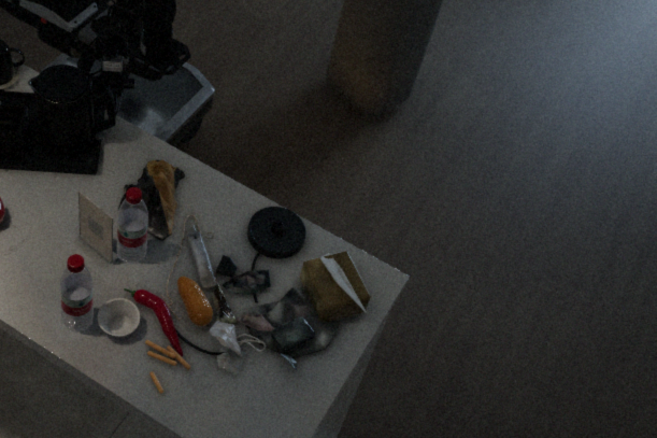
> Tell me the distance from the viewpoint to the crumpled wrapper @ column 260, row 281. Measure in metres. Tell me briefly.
I'd estimate 2.0 m.
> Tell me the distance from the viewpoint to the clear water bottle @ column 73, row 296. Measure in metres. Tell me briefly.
I'd estimate 1.7 m.
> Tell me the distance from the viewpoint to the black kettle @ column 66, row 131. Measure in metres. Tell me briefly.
I'd estimate 2.1 m.
